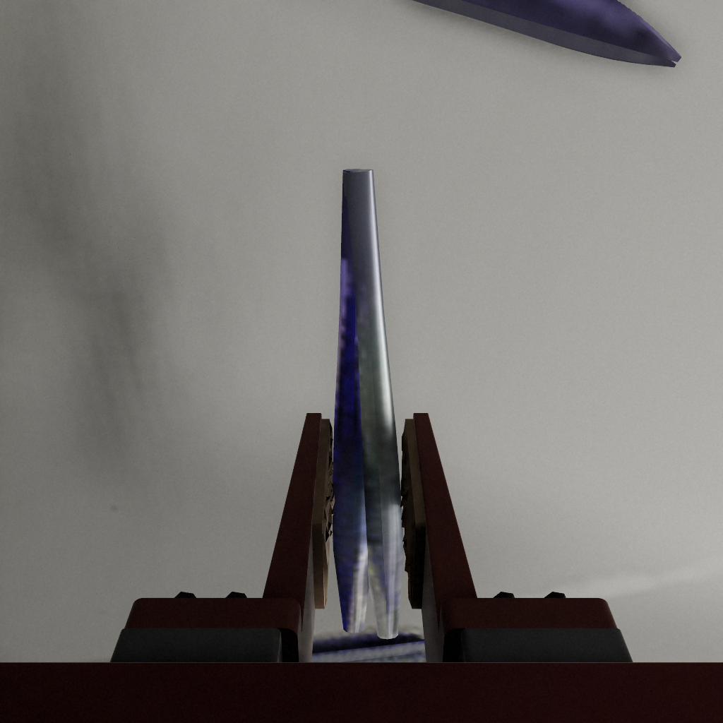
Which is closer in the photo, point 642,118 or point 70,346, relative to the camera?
point 642,118

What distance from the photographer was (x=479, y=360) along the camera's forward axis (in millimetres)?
229

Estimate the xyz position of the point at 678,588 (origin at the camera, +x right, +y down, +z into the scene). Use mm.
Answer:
(114, 82, 273)

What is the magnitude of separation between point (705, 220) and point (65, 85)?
173 millimetres

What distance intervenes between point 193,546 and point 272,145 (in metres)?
0.141

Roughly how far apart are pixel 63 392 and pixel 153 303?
0.043 m

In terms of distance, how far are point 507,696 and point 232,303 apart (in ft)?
0.483

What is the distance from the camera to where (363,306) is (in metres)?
0.159

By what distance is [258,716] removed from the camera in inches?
3.73

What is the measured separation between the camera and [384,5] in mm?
183

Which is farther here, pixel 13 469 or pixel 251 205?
pixel 13 469

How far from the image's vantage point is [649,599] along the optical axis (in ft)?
0.902

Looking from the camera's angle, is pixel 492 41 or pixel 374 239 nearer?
pixel 374 239

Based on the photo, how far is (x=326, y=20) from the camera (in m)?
0.185

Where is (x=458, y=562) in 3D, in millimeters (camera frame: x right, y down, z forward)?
(17, 35, 133)

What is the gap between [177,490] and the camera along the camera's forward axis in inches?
9.87

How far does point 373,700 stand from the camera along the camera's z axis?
0.318 ft
